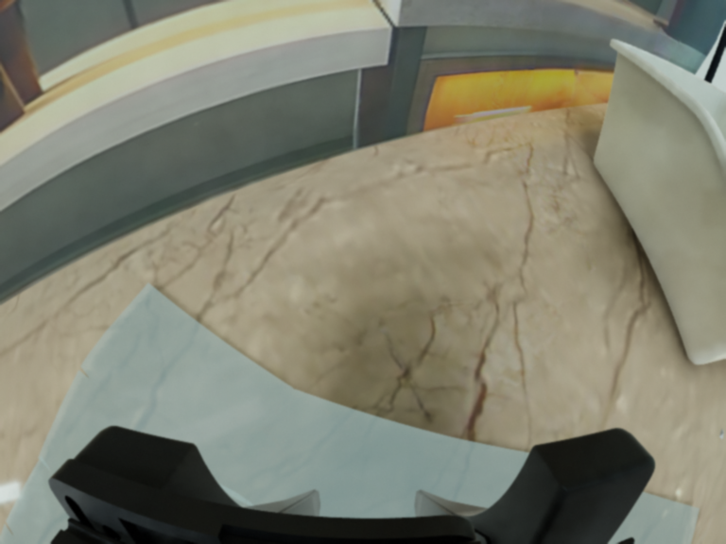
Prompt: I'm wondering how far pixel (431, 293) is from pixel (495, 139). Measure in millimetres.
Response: That's roughly 203 millimetres.

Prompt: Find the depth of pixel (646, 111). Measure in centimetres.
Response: 18.8 centimetres, roughly.

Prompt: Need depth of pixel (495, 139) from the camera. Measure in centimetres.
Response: It's 31.1 centimetres away.

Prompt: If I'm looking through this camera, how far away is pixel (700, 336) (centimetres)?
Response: Somewhere near 15.0 centimetres.

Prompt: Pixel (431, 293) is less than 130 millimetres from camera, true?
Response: Nope.

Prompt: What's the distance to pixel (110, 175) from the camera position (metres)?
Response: I'd estimate 0.192 metres.

